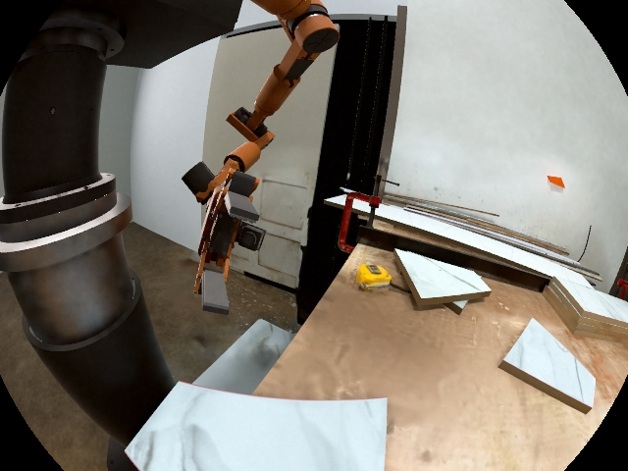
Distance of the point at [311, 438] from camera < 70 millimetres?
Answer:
No.
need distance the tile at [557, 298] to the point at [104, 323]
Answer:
886 millimetres.
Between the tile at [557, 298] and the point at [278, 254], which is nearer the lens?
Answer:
The tile at [557, 298].
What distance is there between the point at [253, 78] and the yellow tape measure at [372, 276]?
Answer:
1743 millimetres.
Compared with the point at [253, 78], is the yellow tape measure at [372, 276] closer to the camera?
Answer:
Yes.
